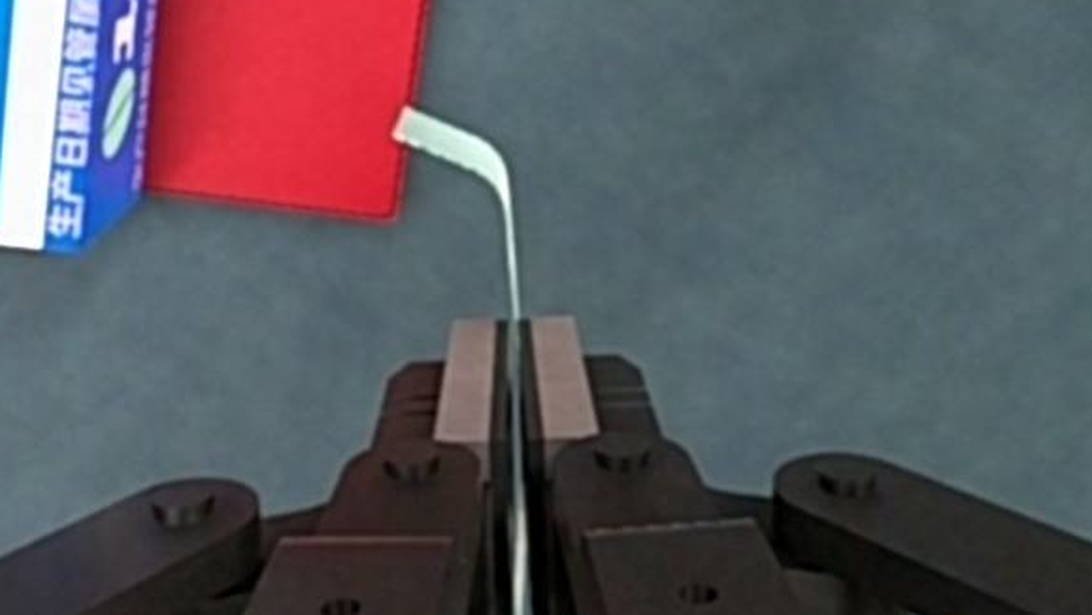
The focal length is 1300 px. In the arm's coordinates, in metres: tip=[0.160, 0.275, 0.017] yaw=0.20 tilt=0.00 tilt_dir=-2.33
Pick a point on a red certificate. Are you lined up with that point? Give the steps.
Red certificate: at (274, 34)
Spot straight below the gripper: (512, 201)
Error right in the picture: about -0.042 m
Error up in the picture: about 0.034 m
Picture right, in the arm's axes = (cos(yaw), sin(yaw)) = (cos(0.20), sin(0.20)) = (0.980, 0.199)
Picture up, in the arm's axes = (-sin(yaw), cos(yaw)) = (-0.199, 0.980)
Move = error right * picture right + error up * picture up = -0.042 * (0.980, 0.199) + 0.034 * (-0.199, 0.980) = (-0.048, 0.025) m
Goal = tip + move = (0.160, 0.275) + (-0.048, 0.025) = (0.112, 0.300) m
Length of the move = sqrt((-0.048)^2 + 0.025^2) = 0.054 m
Lined up (within 0.02 m)? 0.054 >= 0.02, so no
